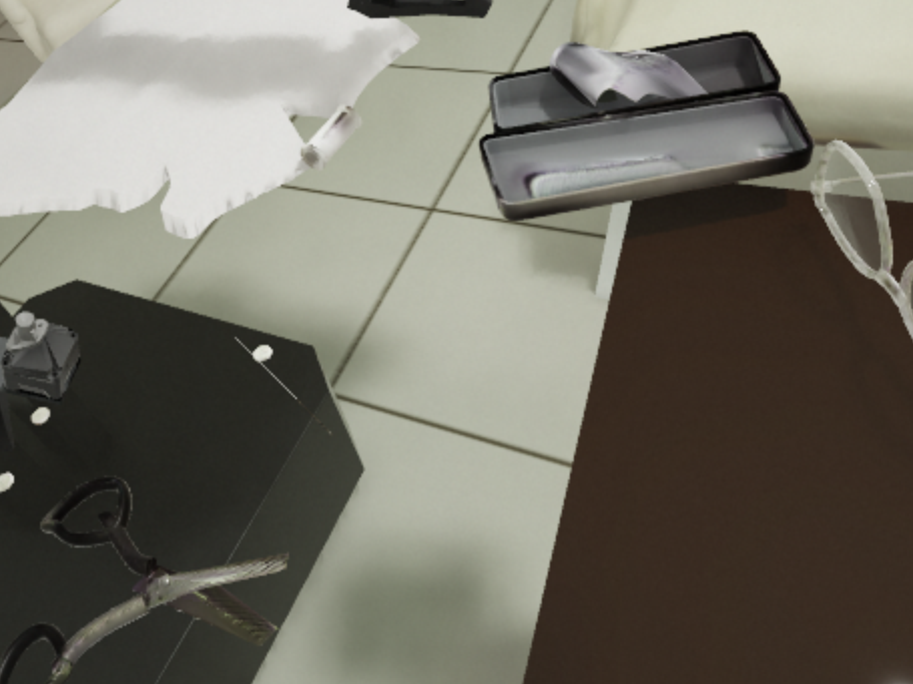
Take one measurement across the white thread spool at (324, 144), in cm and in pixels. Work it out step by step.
True span ~ 5.4 cm
Endpoints: (306, 164), (357, 110)
Apparent span = sqrt((357 - 306)**2 + (164 - 110)**2) = 74 px
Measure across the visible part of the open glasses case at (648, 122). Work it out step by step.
True span ~ 18.1 cm
Endpoints: (479, 153), (788, 97)
Apparent span = sqrt((788 - 479)**2 + (153 - 97)**2) = 314 px
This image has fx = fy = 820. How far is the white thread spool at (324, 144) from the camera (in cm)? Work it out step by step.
Distance from the camera = focal length * true span / apparent span = 820 * 5.4 / 74 = 59.8 cm
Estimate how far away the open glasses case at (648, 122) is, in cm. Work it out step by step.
Distance from the camera = focal length * true span / apparent span = 820 * 18.1 / 314 = 47.3 cm
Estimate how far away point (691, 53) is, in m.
0.541
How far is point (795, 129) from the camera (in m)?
0.465
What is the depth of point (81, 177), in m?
0.644
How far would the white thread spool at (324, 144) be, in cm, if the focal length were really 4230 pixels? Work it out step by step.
Distance from the camera = focal length * true span / apparent span = 4230 * 5.4 / 74 = 308.7 cm
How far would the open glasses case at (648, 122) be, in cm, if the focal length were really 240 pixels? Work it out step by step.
Distance from the camera = focal length * true span / apparent span = 240 * 18.1 / 314 = 13.8 cm
